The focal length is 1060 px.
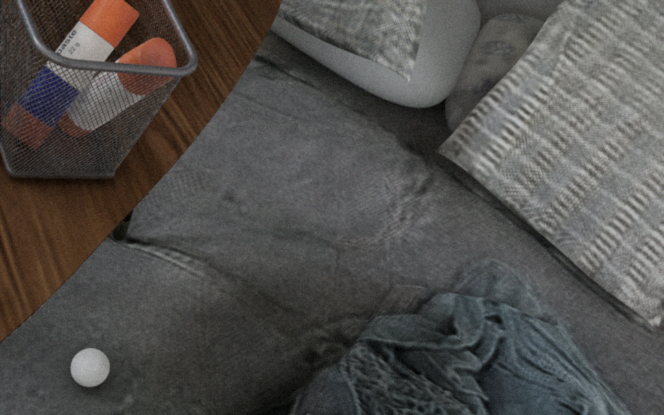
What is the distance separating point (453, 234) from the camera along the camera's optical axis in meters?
1.55

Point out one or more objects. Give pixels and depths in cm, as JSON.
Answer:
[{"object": "mesh cup", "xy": [30, 161], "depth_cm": 64.7}, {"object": "white ball", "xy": [85, 367], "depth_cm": 108.5}]

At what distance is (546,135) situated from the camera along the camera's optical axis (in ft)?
5.21

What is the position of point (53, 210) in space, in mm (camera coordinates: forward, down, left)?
(633, 2, 167)

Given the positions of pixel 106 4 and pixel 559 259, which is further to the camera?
pixel 559 259

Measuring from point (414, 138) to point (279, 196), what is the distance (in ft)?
1.07

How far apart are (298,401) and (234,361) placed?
0.09 metres

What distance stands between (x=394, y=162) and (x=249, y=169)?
0.26m

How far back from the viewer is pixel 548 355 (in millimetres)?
1415

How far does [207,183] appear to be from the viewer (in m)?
1.43

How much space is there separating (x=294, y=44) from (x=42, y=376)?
0.77 m

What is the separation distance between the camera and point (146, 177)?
691 millimetres

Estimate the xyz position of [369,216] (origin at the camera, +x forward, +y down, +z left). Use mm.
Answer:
(1498, 12, -54)

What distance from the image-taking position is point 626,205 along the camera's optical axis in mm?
1576

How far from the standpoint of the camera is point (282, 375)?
1227 millimetres

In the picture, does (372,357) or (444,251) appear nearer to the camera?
(372,357)

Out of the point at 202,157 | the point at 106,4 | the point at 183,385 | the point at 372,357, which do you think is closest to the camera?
the point at 106,4

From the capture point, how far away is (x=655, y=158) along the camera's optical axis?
1574 millimetres
